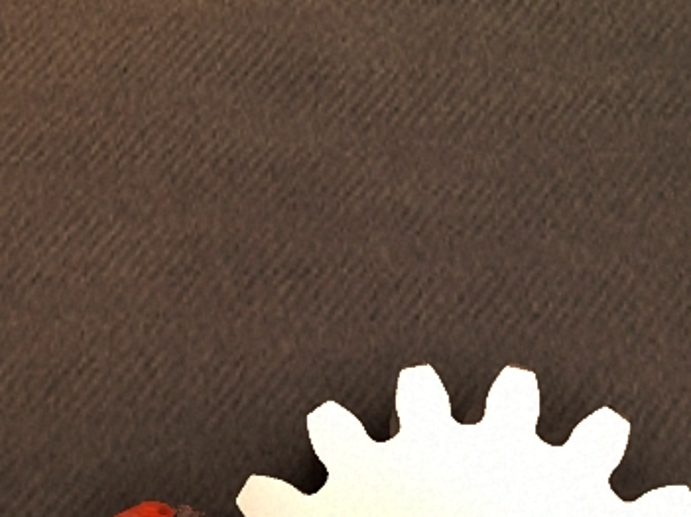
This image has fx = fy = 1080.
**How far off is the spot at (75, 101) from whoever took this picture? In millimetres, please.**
123 millimeters.

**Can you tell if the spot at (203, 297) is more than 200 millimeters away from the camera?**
No.

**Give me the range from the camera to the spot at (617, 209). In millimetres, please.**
119 millimeters.

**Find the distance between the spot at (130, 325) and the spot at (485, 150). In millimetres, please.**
44 millimeters.

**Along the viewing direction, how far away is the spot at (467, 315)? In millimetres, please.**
117 millimeters.

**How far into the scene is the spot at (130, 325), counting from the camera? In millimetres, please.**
118 millimeters.

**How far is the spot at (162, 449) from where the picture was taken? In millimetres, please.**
115 millimeters.

